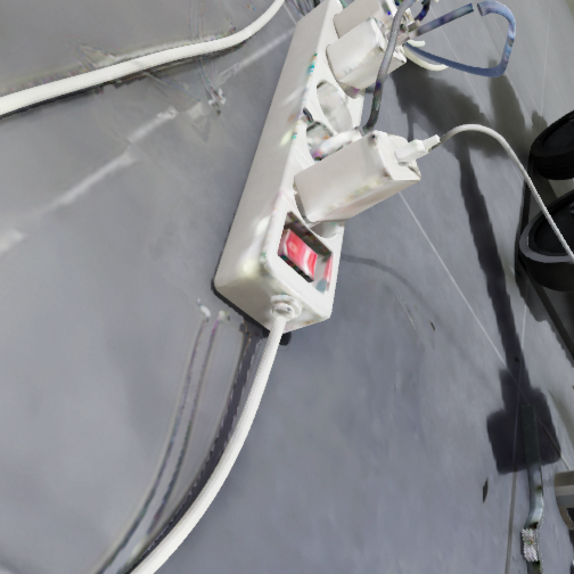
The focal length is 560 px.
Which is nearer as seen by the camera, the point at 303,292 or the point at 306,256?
the point at 303,292

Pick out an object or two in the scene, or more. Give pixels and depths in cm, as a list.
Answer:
- white charger (384, 155): 26.5 cm

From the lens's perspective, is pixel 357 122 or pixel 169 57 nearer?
pixel 169 57

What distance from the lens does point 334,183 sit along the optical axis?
28.2 centimetres

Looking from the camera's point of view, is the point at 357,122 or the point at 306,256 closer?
the point at 306,256

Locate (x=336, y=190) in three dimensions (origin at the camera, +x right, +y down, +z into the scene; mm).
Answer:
(25, -48, 281)

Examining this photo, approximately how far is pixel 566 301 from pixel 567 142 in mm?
260

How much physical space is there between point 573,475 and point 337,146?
0.44 meters

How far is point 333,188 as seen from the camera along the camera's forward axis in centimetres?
28.2

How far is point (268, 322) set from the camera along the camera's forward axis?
0.961 ft

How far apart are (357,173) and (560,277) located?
45.2 centimetres

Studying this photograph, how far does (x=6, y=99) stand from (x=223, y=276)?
115mm

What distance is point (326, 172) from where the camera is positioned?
28.4cm

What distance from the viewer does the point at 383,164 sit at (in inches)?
10.35

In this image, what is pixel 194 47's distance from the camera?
325 millimetres

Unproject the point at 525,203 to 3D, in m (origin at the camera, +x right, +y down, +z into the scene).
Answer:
(0.350, -0.123, 0.819)

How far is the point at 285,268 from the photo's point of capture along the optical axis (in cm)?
26.8

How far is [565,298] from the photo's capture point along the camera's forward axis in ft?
2.61
